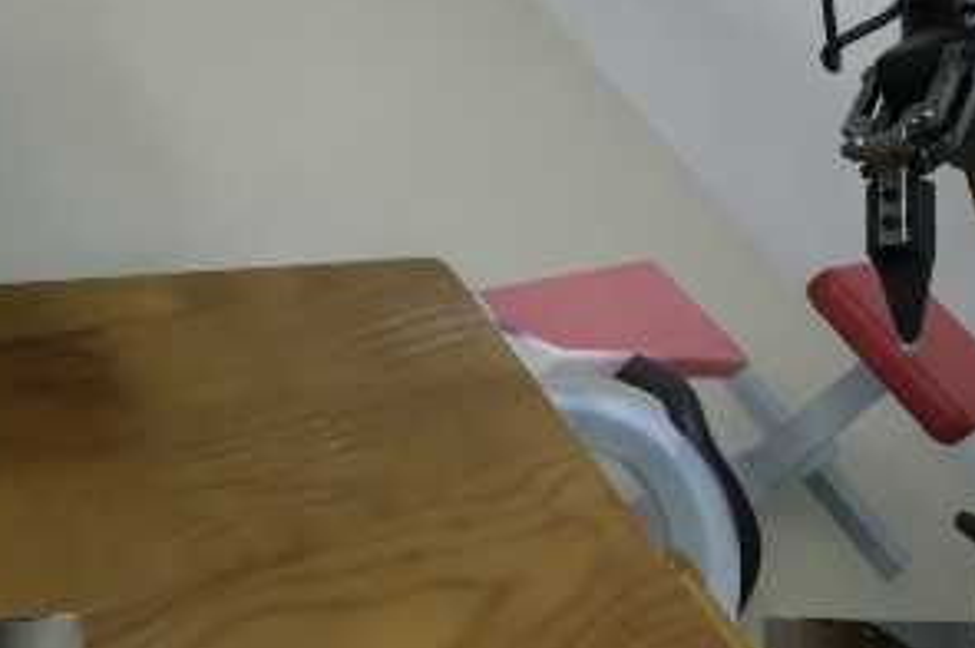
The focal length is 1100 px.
Tool tip moves 32 cm along its heading. Still short of the spot at pixel column 166, row 487 afterwards? Answer in JSON.
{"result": false}
Hey, is the hand aimed at the spot at pixel column 166, row 487 to within about 4 cm? Answer in JSON.
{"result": false}
I need to know whether the spot at pixel column 160, row 567 is less than 50 cm from the hand's fingertips. Answer in JSON.
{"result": true}
